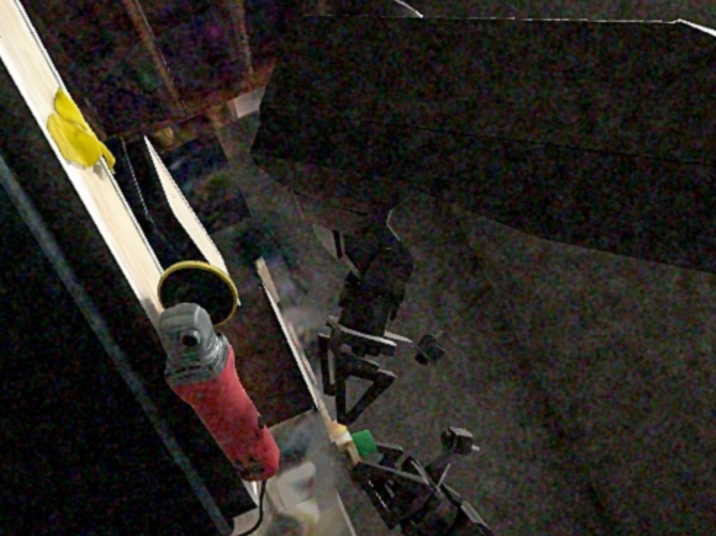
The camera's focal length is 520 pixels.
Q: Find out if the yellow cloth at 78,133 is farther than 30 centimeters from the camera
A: yes
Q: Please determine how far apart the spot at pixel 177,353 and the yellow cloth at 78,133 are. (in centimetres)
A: 26.9 centimeters
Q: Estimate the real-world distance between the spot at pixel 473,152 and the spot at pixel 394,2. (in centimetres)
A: 11.5 centimeters
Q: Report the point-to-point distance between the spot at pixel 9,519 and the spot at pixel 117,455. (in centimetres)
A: 15.1 centimeters
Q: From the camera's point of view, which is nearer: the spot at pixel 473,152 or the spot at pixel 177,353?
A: the spot at pixel 473,152
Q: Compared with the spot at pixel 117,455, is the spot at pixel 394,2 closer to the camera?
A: yes
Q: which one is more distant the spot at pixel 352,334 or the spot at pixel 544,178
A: the spot at pixel 352,334
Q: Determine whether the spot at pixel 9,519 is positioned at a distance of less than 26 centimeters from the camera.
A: no
